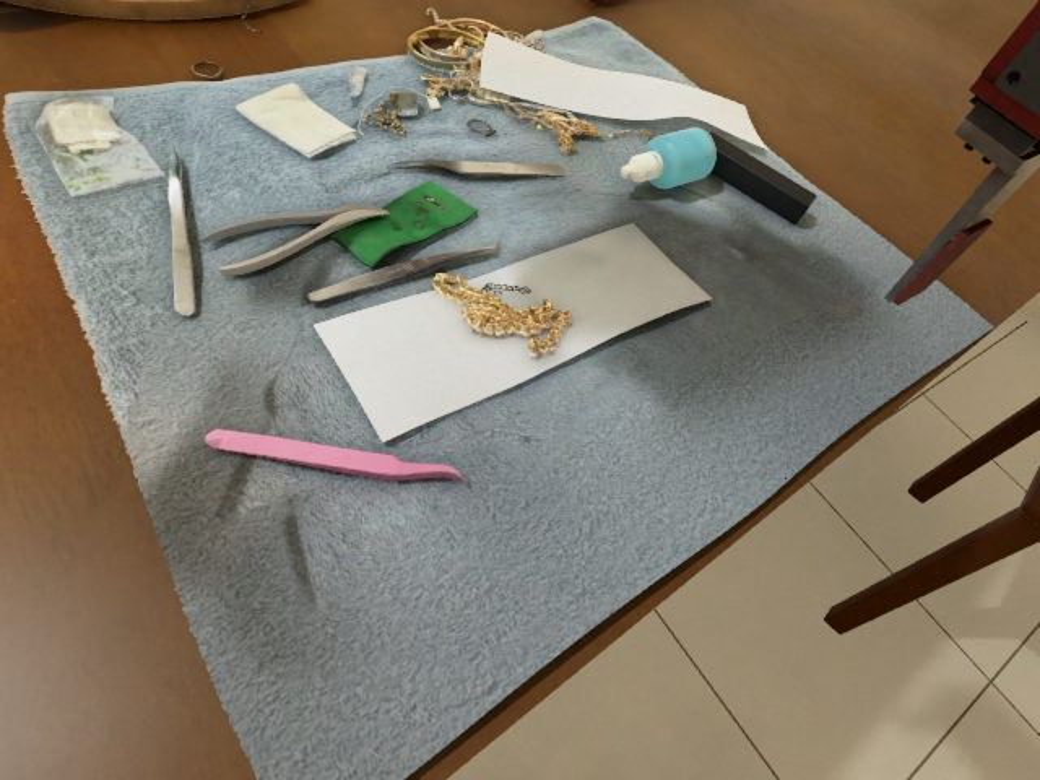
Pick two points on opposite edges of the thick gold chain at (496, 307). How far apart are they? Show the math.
True size: about 7.7 cm
Opposite edges: (432, 278), (560, 336)
Apparent size = sqrt((560 - 432)^2 + (336 - 278)^2) = 141 px
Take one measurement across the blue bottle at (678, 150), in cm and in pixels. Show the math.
True size: about 3.5 cm
Opposite edges: (674, 132), (686, 183)
Apparent size = sqrt((686 - 674)^2 + (183 - 132)^2) = 52 px
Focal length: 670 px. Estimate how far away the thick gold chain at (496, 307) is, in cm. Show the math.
Distance from the camera = focal length * true size / apparent size = 670 * 7.7 / 141 = 36.6 cm
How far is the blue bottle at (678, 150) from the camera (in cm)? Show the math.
Distance from the camera = focal length * true size / apparent size = 670 * 3.5 / 52 = 45.1 cm
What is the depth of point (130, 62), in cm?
43.9
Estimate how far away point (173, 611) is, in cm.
25.6
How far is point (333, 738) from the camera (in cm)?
23.7
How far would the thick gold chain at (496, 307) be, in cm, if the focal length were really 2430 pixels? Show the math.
Distance from the camera = focal length * true size / apparent size = 2430 * 7.7 / 141 = 132.7 cm
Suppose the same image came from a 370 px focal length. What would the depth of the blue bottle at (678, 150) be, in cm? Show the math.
Distance from the camera = focal length * true size / apparent size = 370 * 3.5 / 52 = 24.9 cm
